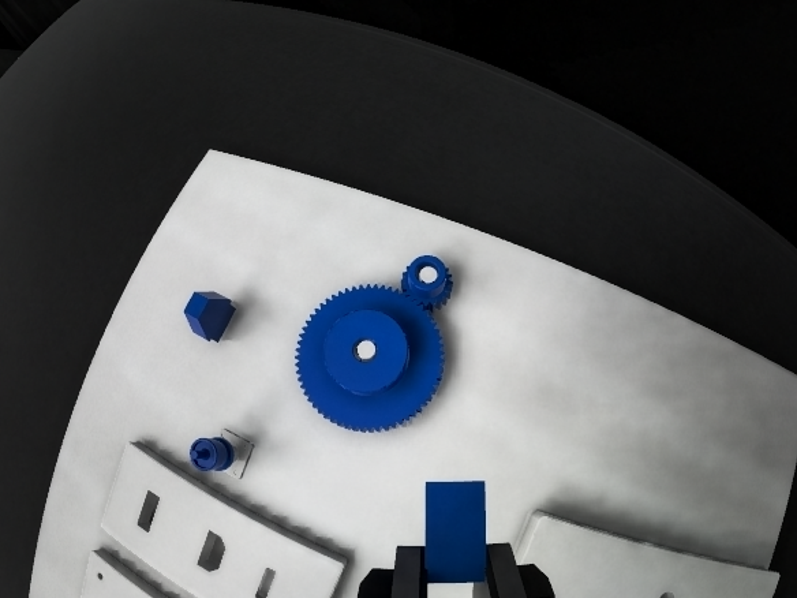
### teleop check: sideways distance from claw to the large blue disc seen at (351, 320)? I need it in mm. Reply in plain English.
Taken left-right from the claw, the large blue disc seen at (351, 320) is located 34 mm left.

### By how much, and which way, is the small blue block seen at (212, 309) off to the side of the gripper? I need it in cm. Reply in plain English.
In the left-right direction, the small blue block seen at (212, 309) is displaced from the claw by 9.6 cm left.

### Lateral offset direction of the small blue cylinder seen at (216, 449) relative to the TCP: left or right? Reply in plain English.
From the hand's current position, the small blue cylinder seen at (216, 449) is to the left.

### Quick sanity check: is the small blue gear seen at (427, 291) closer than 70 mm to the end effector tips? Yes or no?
no

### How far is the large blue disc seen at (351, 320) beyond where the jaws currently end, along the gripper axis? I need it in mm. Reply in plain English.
The forward offset of the large blue disc seen at (351, 320) from the gripper's fingertips along the gripper's pointing direction is 97 mm.

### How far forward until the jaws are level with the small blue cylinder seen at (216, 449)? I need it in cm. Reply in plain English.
The fingertips would come level with the small blue cylinder seen at (216, 449) after a forward move of 6.7 cm.

